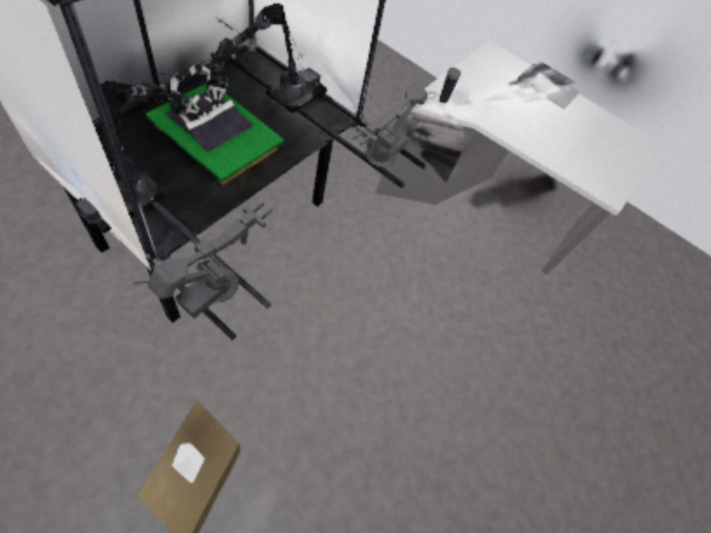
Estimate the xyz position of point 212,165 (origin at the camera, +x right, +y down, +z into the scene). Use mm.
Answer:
(-605, -429, 1973)

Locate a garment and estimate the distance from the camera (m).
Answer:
(218,134), 2.053 m

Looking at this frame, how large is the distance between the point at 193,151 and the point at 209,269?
64.9 cm

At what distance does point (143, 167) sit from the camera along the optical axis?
1.997 m

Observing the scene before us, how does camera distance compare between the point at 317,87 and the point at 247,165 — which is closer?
the point at 247,165

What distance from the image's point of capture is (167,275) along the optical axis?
1412 mm

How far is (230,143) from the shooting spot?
2.051 metres

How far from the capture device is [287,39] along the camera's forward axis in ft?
6.703

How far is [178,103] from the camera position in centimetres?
194.2

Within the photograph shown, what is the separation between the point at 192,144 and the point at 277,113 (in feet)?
1.584

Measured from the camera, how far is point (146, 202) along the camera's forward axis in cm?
186.1

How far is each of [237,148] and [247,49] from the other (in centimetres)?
79.9

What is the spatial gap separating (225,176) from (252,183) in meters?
0.136

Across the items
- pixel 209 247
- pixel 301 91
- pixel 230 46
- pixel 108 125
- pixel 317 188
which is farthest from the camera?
pixel 317 188

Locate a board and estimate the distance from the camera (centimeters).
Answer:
(244, 158), 202.0 centimeters

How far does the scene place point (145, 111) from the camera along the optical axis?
215.5 cm

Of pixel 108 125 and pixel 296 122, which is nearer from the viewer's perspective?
pixel 108 125

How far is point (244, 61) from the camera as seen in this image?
2.444 metres

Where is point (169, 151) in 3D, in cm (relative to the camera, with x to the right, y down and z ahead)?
(-82.6, -51.1, 206.2)
